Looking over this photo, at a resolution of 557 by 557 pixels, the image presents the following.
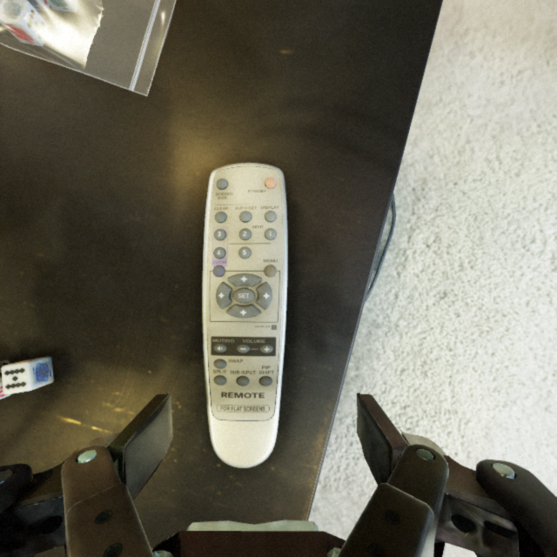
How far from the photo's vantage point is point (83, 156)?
0.176m

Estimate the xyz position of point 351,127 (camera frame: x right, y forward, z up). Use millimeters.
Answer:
(47, 176, 97)

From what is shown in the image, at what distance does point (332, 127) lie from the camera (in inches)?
6.94

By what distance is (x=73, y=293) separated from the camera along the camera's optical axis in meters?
0.170

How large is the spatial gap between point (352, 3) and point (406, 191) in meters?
0.454

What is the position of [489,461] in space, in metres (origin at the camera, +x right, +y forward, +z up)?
(0.060, 0.078, -0.052)

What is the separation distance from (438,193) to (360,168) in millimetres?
506

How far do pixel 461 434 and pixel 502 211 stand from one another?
0.462 metres

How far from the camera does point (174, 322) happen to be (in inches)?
6.63

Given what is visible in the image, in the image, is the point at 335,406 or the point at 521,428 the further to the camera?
the point at 521,428

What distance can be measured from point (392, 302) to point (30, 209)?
22.10 inches

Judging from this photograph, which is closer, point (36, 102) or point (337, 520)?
point (36, 102)

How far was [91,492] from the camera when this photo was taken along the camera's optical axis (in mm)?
68

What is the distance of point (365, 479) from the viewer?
0.540 metres

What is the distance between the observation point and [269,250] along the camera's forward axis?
0.498ft

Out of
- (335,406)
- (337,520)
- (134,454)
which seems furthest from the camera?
(337,520)

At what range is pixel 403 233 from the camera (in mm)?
573

